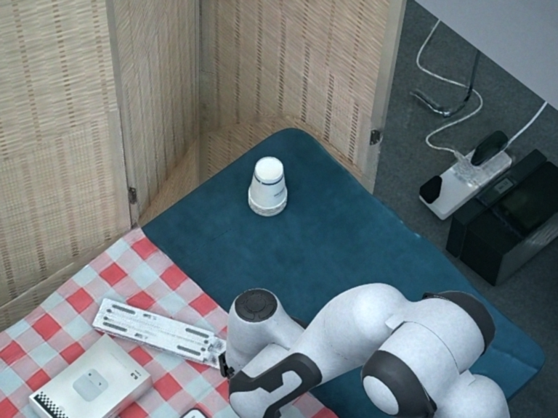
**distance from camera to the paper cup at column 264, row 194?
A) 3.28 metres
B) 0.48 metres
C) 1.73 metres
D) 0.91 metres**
A) 3.28 metres

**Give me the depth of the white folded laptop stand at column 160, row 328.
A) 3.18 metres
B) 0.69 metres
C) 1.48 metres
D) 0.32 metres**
A) 3.18 metres

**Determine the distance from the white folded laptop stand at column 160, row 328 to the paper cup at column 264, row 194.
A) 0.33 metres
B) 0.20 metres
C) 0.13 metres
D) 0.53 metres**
A) 0.33 metres

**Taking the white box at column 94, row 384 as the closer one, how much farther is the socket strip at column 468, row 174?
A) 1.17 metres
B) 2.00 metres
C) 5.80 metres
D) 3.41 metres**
A) 1.17 metres

